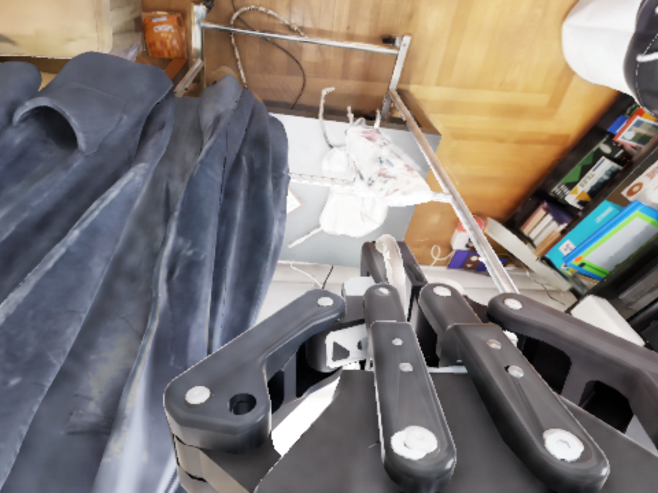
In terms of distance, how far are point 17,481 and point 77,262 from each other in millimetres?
227

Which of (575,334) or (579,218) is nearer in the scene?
(575,334)

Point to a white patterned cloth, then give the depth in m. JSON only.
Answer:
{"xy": [398, 189], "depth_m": 0.882}

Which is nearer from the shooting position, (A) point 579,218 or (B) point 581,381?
(B) point 581,381

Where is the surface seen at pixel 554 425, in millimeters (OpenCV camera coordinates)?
(41, 33, 78)

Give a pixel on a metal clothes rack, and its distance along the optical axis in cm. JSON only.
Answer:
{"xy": [490, 259], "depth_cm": 74.3}

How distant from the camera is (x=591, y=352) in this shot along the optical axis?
10.7 cm

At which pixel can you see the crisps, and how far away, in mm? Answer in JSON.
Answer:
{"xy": [170, 40], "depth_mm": 1402}

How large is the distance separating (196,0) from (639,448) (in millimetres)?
1647

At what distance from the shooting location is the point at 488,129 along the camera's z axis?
1757mm

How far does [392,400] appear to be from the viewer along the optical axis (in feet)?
0.264

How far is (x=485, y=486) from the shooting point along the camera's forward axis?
73mm

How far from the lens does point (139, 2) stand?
1329mm

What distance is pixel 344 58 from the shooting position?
152.9 centimetres

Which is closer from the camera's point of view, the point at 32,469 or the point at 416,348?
the point at 416,348

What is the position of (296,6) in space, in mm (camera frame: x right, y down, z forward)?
(-117, -841, 1409)

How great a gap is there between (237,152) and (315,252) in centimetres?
73.5

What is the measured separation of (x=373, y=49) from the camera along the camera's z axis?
142.5cm

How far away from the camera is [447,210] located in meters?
1.992

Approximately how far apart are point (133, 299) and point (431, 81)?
1.441 meters
